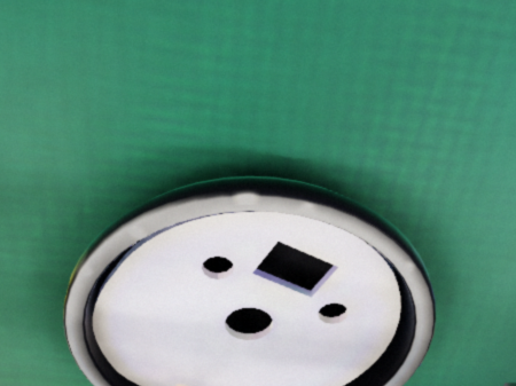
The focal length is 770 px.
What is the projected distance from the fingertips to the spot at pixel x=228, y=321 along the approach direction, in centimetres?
approx. 2 centimetres

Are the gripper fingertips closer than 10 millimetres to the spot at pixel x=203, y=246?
no

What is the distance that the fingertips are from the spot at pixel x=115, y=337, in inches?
approx. 1 inch

